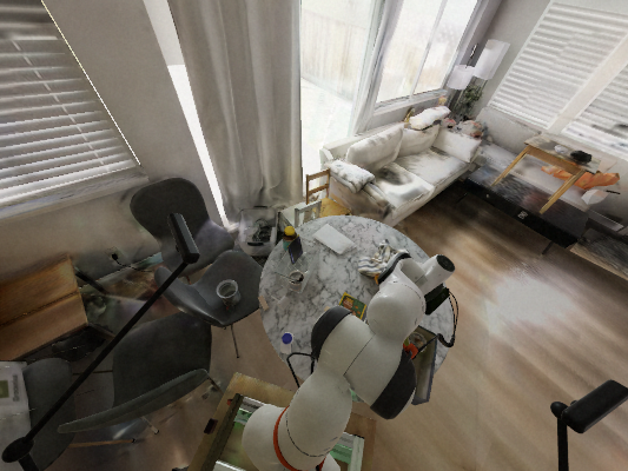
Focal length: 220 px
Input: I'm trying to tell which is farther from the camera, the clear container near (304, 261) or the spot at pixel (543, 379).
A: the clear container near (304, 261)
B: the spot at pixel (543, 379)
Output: B
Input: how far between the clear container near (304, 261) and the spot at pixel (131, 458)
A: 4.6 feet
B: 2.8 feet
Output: A
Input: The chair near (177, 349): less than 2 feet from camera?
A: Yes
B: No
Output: B
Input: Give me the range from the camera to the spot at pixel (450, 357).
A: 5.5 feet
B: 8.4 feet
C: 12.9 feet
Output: A
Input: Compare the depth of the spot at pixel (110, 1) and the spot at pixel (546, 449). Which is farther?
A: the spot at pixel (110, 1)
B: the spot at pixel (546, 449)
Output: B
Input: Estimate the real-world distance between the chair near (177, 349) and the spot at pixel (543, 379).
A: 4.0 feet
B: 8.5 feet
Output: B
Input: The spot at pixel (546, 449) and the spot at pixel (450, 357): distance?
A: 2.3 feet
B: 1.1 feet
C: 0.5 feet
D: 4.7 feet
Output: A
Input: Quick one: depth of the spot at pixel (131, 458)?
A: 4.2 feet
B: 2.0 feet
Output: A
